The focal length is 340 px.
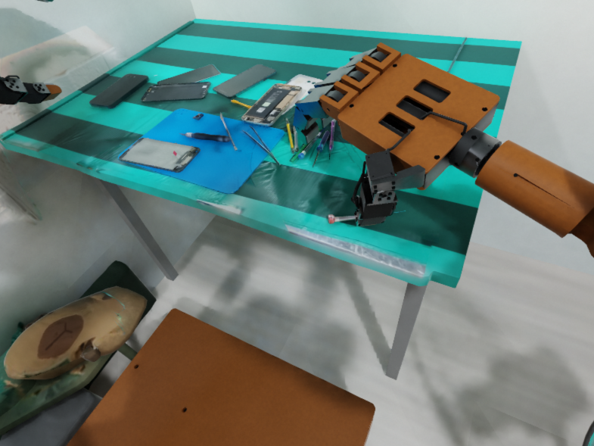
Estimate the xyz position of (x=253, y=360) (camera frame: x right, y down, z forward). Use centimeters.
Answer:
(-10.5, 33.1, 82.9)

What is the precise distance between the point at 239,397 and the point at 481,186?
0.69 metres

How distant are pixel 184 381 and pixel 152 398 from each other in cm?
7.7

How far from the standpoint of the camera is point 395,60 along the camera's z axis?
0.40 meters

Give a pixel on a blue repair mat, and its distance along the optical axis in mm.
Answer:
[223, 170], 611 mm

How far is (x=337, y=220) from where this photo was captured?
49.9cm

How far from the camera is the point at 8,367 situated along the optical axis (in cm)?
84.3

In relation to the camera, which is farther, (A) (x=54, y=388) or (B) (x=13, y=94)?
(A) (x=54, y=388)

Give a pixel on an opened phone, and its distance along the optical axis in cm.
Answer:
[265, 109], 71.4 cm

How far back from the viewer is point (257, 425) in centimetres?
73.8

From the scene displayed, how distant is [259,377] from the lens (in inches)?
31.58

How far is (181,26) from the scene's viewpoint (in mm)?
1122

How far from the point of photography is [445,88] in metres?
0.37

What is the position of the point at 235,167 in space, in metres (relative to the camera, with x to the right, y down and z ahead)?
(-0.109, -0.099, 0.613)

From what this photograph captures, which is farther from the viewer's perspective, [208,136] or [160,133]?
[160,133]

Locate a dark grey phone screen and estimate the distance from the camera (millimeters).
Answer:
(212, 69), 893 millimeters

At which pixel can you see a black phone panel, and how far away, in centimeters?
[153, 96], 82.6 centimeters

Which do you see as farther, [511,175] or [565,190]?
[511,175]

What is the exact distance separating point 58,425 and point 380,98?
107.5cm

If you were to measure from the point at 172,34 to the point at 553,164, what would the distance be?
1138 millimetres

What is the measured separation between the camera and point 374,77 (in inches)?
15.47
